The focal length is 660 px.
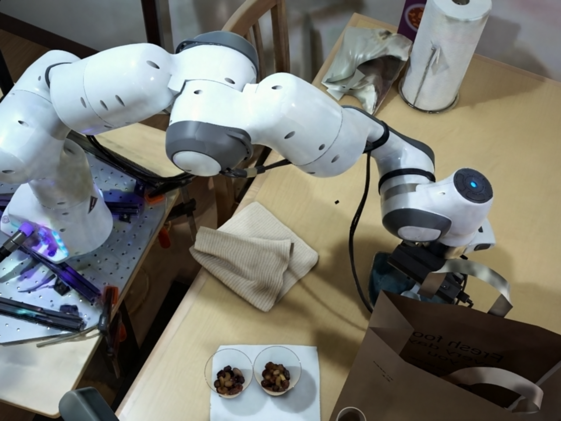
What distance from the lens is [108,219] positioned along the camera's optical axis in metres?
1.330

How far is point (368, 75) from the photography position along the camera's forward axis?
1.692m

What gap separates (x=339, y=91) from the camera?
167.9 cm

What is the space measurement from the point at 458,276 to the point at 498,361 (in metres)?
0.208

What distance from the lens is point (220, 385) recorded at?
4.022ft

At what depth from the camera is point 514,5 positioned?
1724 millimetres

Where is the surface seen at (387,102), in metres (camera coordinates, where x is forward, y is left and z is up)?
(1.678, -0.273, 0.276)

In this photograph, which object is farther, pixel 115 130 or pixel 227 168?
pixel 115 130

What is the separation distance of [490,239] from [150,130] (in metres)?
0.828

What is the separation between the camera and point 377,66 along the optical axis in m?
1.726

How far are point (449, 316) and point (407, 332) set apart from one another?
9.7 cm

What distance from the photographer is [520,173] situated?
157.7 cm

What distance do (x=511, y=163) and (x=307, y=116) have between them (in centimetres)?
88.0

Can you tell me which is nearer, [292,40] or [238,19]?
[238,19]

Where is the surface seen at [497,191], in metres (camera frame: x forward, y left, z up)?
(1.542, -0.511, 0.045)

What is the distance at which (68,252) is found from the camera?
4.230 feet

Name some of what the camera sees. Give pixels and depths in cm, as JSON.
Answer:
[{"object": "crumpled snack bag", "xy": [356, 49], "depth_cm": 163.8}, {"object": "white paper towel roll", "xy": [448, 37], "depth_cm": 147.4}, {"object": "beige cloth", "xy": [241, 258], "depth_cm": 136.2}]

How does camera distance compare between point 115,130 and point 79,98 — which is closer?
point 79,98
